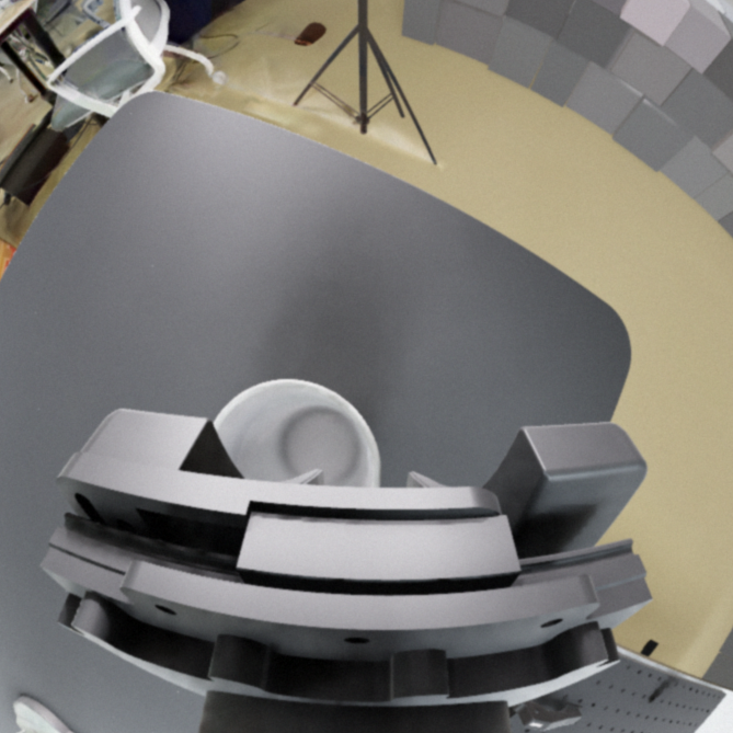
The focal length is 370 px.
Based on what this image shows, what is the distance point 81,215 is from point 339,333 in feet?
1.111

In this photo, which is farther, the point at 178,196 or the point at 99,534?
the point at 178,196

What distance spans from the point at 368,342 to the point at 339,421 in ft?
0.219

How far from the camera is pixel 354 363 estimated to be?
0.294 meters

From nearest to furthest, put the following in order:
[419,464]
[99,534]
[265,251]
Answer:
[99,534] < [419,464] < [265,251]

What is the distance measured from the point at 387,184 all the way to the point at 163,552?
33.8cm

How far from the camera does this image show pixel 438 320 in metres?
0.298

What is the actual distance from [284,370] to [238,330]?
0.175ft

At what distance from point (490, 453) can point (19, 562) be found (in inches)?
21.48

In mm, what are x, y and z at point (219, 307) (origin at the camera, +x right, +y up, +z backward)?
(-126, 50, -299)

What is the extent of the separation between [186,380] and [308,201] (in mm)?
193

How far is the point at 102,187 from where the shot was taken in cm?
31.7

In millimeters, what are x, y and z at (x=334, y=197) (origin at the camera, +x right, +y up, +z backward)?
(-29, 153, -312)

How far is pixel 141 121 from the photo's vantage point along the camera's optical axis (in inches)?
12.95

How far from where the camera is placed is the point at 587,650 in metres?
0.028

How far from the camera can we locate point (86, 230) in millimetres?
310

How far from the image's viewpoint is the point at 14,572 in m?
0.260

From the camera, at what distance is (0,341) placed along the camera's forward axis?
0.967 ft

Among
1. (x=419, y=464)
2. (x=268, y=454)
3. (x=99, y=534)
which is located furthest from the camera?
(x=419, y=464)

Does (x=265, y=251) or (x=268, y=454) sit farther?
(x=265, y=251)

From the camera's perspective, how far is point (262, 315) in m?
0.298

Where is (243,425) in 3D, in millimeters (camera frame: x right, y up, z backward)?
(-67, -33, -195)

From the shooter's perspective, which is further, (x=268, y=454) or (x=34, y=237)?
(x=34, y=237)
